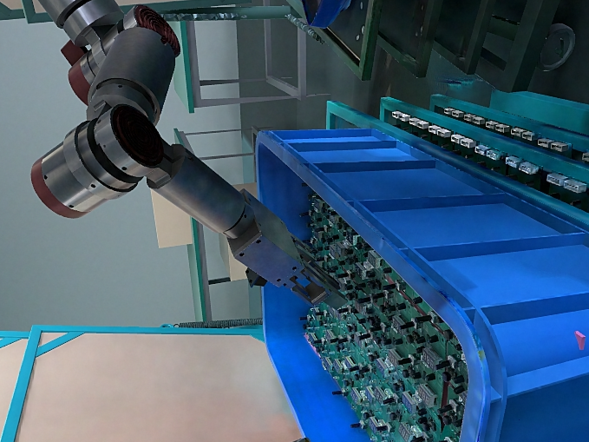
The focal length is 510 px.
The blue plastic bin at (x=512, y=252) or the circuit panel at (x=389, y=372): which one is farther away from the camera? Answer in a sentence. -> Between the blue plastic bin at (x=512, y=252) and the circuit panel at (x=389, y=372), the one lying at greater depth is the circuit panel.
depth from camera for the spot at pixel (x=345, y=35)
A rough figure will do. Answer in a sentence. -> Along the camera's viewing axis, the spot at pixel (x=345, y=35) is 1.08 m out.
Say the depth of the spot at pixel (x=382, y=50). A rough figure will do. Answer in a sentence. -> From the viewpoint of this photo, the spot at pixel (x=382, y=50) is 2.03 m away.
camera-to-spot at pixel (x=539, y=115) minus camera-to-spot at pixel (x=342, y=337)? A rough figure will do. Answer in a sentence. -> With the spot at pixel (x=342, y=337) set to zero depth, the spot at pixel (x=539, y=115) sits at 0.26 m.
Now determine: the spot at pixel (x=585, y=9) or the spot at pixel (x=150, y=90), which is farther from the camera? Answer in a sentence. -> Of the spot at pixel (x=585, y=9) and the spot at pixel (x=150, y=90), the one farther from the camera is the spot at pixel (x=585, y=9).
I'd like the distance from the camera to the spot at pixel (x=366, y=346). A rough figure will do. Answer in a sentence. -> The depth at the spot at pixel (x=366, y=346) is 0.72 m.
